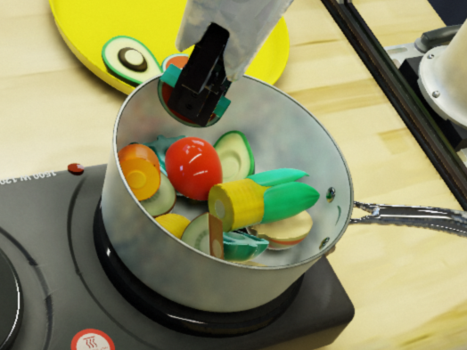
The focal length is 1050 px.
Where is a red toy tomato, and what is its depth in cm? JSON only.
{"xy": [184, 158], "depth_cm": 79.5}
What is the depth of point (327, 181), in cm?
81.5
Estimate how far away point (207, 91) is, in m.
0.712
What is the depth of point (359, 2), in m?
1.198
